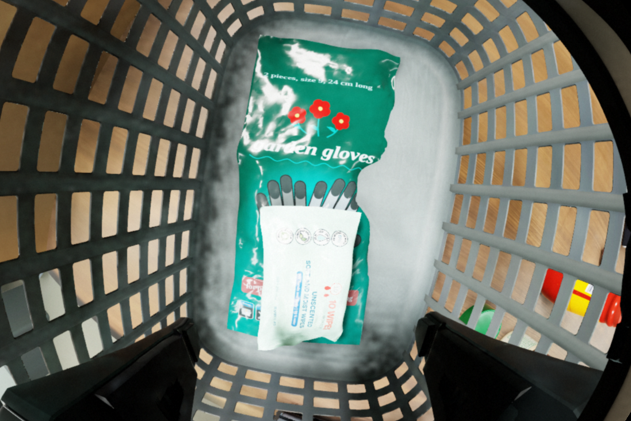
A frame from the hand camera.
**Question:** Relative to my fingertips, how far to the side is the plastic basket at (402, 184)? Tell me briefly.
**Answer:** My estimate is 0.091 m to the right.

**Question:** How should I move — left/right, up/down — so the gripper aims at the surface at (417, 397)? Tell me briefly.
**Answer:** Translate 0.160 m to the right and 0.265 m down.

**Question:** Should the end effector go left or right so it's aligned with the surface at (482, 85)? Tell me briefly.
**Answer:** For the surface at (482, 85), it's right.

**Question:** Is the plastic basket still farther away than 0.1 m along the line the tool tip is pointing? (yes/no)
**Answer:** Yes

**Question:** Forward gap along the gripper's axis between gripper tips and the surface at (417, 397)? Tell me briefly.
**Answer:** 0.106 m more.

**Question:** If I'm looking through this camera, how far away is the surface at (482, 85)? Tell me briefly.
**Answer:** 0.243 m, roughly.

